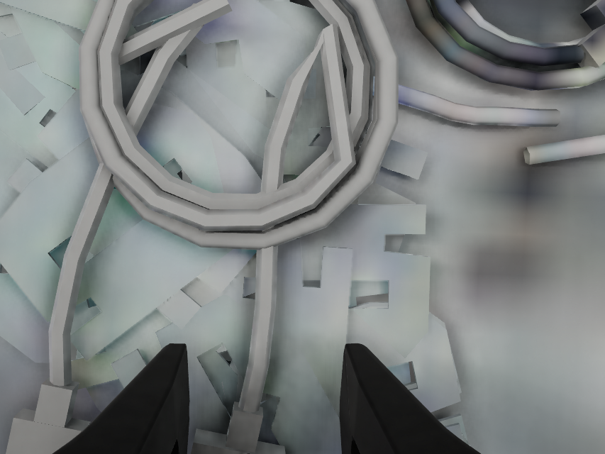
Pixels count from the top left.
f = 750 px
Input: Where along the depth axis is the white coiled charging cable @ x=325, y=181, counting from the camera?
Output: ~11.6 centimetres.
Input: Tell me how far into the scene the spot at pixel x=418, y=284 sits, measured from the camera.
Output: ~12.9 centimetres.
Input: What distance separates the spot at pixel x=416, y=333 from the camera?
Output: ~13.1 centimetres.
